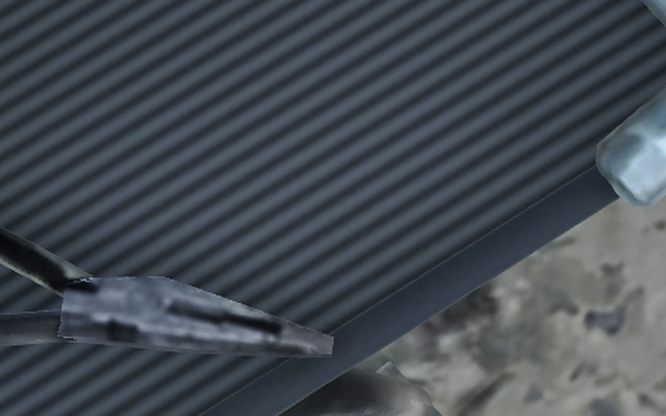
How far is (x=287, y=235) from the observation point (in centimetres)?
98.4

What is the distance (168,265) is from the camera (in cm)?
98.1

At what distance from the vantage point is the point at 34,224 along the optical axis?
38.66 inches

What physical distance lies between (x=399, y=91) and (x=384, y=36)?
0.70 inches

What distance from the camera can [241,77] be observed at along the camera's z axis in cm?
99.3

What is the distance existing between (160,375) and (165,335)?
0.076 ft

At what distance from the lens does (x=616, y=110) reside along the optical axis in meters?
0.99

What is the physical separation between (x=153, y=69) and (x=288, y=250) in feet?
0.23

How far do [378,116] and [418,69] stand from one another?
1.9 cm

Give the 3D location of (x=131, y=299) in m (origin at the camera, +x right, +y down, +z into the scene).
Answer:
(-0.059, 0.027, 0.957)

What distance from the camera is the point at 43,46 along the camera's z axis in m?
0.99

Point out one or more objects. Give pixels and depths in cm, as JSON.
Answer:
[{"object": "needle nose pliers", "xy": [144, 325], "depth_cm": 95.6}]

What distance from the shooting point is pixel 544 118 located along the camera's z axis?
0.99 metres

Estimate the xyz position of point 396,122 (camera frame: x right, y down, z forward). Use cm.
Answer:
(1.9, -2.6, 99.2)

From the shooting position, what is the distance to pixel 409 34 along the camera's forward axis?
3.272 ft
